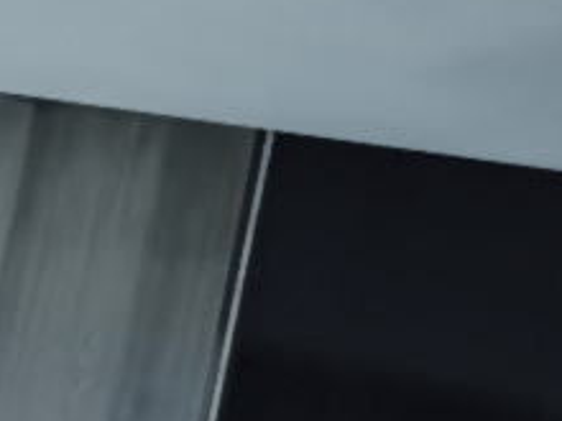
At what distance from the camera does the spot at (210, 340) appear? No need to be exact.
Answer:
44 inches
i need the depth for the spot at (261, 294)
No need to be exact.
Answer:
43 inches
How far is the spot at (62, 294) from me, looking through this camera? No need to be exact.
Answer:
46 inches
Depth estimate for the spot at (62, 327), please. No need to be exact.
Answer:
46 inches
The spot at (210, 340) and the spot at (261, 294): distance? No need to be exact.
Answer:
3 inches
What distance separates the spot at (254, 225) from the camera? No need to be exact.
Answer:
44 inches
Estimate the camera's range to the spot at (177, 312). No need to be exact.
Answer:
44 inches
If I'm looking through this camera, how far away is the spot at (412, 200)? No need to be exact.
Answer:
42 inches
